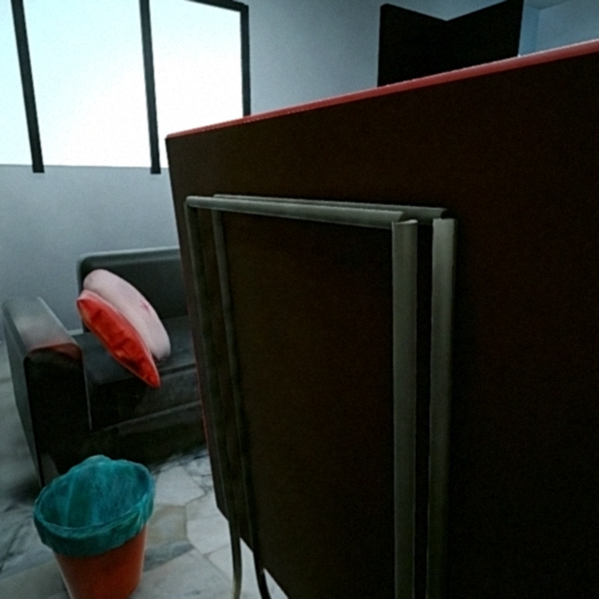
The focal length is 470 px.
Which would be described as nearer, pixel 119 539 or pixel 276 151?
pixel 276 151

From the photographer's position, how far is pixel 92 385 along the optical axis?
5.181ft

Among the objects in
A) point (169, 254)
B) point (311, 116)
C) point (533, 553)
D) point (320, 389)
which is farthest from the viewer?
point (169, 254)

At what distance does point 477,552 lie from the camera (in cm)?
47.7

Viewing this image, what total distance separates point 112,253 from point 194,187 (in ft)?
5.029

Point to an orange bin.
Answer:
(96,542)

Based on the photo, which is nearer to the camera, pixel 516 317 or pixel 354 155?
pixel 516 317

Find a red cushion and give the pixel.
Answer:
(129, 346)

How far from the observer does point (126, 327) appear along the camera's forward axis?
1500 millimetres

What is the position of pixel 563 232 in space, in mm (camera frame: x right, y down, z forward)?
(191, -48, 338)

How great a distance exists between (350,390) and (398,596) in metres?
0.233

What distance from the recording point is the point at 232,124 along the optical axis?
0.692 meters

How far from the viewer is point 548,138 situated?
33.2cm

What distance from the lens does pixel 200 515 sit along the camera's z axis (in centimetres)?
151.4

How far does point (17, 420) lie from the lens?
2.114m

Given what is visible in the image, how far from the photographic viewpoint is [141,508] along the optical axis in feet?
3.727

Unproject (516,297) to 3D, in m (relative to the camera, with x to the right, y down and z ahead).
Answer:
(0.176, -0.002, 0.380)

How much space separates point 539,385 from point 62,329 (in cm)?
161.1

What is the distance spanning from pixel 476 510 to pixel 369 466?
0.525 feet
